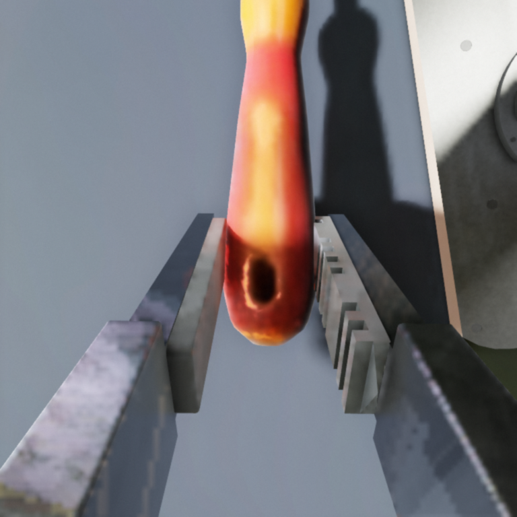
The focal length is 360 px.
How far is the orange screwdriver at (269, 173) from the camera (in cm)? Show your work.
Actual size: about 1.7 cm
Edges: (232, 173), (312, 173)
Size in pixels = 312 - 232 = 80 px
Depth = focal length * actual size / size in pixels = 360 * 1.7 / 80 = 7.7 cm
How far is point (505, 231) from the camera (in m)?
0.447
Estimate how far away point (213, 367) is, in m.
0.128
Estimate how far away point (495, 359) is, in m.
0.815
